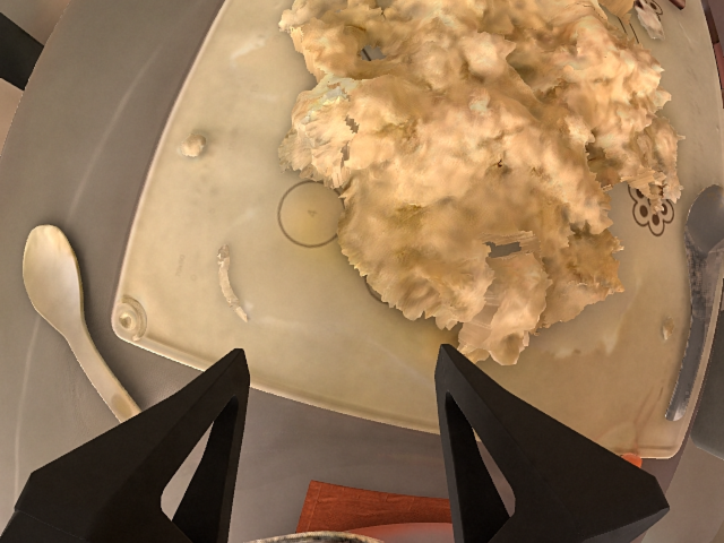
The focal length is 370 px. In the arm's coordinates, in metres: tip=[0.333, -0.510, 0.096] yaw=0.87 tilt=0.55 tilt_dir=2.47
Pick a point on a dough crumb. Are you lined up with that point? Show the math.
Dough crumb: at (194, 140)
Spot straight below the gripper: (349, 320)
Error right in the image ≈ -0.110 m
Error up in the image ≈ 0.120 m
Image right, in the arm's axes = (cos(yaw), sin(yaw)) = (cos(0.87), sin(0.87)) = (0.645, 0.764)
Image up, in the arm's axes = (-sin(yaw), cos(yaw)) = (-0.764, 0.645)
Move = error right × image right + error up × image up = -0.110 × (0.645, 0.764) + 0.120 × (-0.764, 0.645) = (-0.163, -0.007) m
Target = tip + move = (0.333, -0.510) + (-0.163, -0.007) = (0.170, -0.517) m
Length of the move = √((-0.163)² + (-0.007)²) = 0.163 m
Lined up (within 0.02 m)? 0.163 ≥ 0.02, so no
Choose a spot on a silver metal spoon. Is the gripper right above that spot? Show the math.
Silver metal spoon: at (700, 251)
Spot straight below the gripper: (349, 320)
Error right in the image ≈ 0.310 m
Error up in the image ≈ 0.054 m
Image right, in the arm's axes = (cos(yaw), sin(yaw)) = (cos(0.87), sin(0.87)) = (0.645, 0.764)
Image up, in the arm's axes = (-sin(yaw), cos(yaw)) = (-0.764, 0.645)
Move = error right × image right + error up × image up = 0.310 × (0.645, 0.764) + 0.054 × (-0.764, 0.645) = (0.159, 0.272) m
Target = tip + move = (0.333, -0.510) + (0.159, 0.272) = (0.492, -0.238) m
Length of the move = √(0.159² + 0.272²) = 0.315 m
Lined up (within 0.02 m)? 0.315 ≥ 0.02, so no
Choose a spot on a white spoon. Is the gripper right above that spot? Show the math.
White spoon: at (46, 244)
Spot straight below the gripper: (349, 320)
Error right in the image ≈ -0.251 m
Error up in the image ≈ 0.049 m
Image right, in the arm's axes = (cos(yaw), sin(yaw)) = (cos(0.87), sin(0.87)) = (0.645, 0.764)
Image up, in the arm's axes = (-sin(yaw), cos(yaw)) = (-0.764, 0.645)
Move = error right × image right + error up × image up = -0.251 × (0.645, 0.764) + 0.049 × (-0.764, 0.645) = (-0.199, -0.160) m
Target = tip + move = (0.333, -0.510) + (-0.199, -0.160) = (0.134, -0.670) m
Length of the move = √((-0.199)² + (-0.160)²) = 0.255 m
Lined up (within 0.02 m)? 0.255 ≥ 0.02, so no
